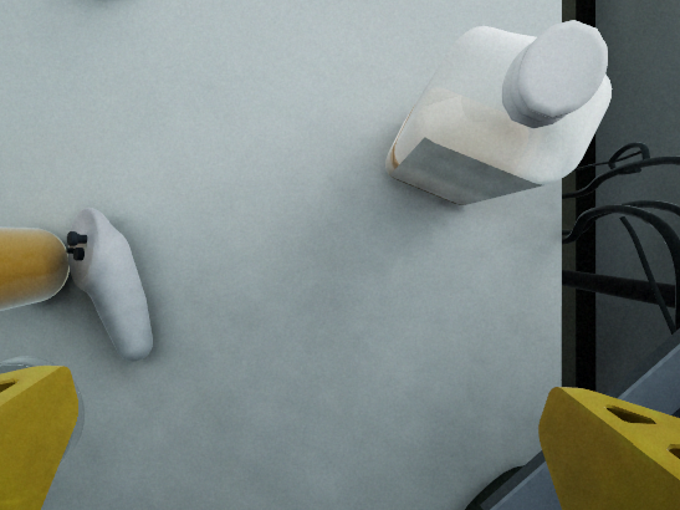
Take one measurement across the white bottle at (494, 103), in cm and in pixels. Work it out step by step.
Actual span ≈ 8.2 cm
Endpoints: (435, 73), (586, 149)
Span in the image = sqrt((586 - 435)^2 + (149 - 73)^2) = 169 px
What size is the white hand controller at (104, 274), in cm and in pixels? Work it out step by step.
Actual span ≈ 13.2 cm
Endpoints: (83, 209), (132, 361)
Span in the image = sqrt((132 - 83)^2 + (361 - 209)^2) = 160 px
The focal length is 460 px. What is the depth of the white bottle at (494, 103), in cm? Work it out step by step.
Depth = focal length * actual span / span in the image = 460 * 8.2 / 169 = 22.3 cm
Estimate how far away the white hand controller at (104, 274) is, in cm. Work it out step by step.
Depth = focal length * actual span / span in the image = 460 * 13.2 / 160 = 38.0 cm
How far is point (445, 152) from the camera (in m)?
0.25
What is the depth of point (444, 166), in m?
0.28
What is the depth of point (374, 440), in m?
0.40
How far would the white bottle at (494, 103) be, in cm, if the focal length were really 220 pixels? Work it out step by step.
Depth = focal length * actual span / span in the image = 220 * 8.2 / 169 = 10.7 cm
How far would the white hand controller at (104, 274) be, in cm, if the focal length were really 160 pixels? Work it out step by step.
Depth = focal length * actual span / span in the image = 160 * 13.2 / 160 = 13.2 cm
